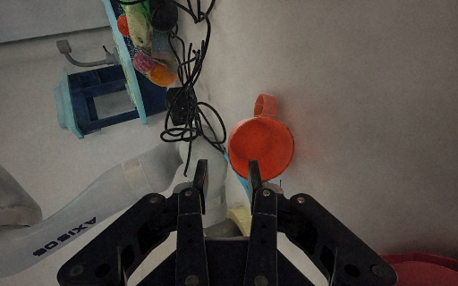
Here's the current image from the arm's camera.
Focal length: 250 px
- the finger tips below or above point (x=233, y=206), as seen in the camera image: above
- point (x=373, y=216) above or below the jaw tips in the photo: below
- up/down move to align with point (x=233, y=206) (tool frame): 22 cm down
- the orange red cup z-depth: 26 cm
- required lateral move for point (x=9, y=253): left
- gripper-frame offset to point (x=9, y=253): 29 cm to the left; 18 cm down; 7 cm forward
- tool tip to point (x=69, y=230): 30 cm
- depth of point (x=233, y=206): 48 cm
